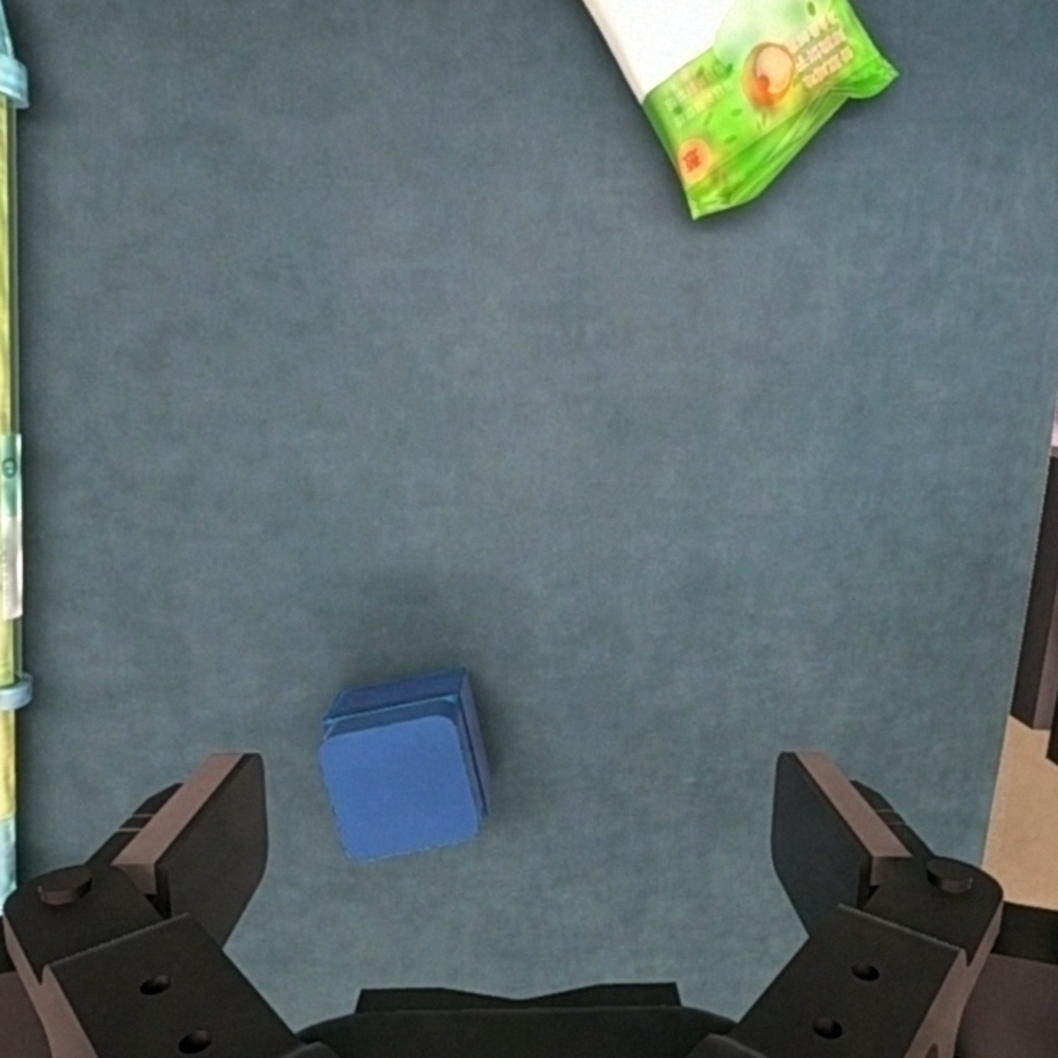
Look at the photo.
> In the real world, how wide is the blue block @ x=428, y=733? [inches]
Around 3.0in, I'd say.
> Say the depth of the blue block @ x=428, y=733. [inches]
About 14.2in from the camera.
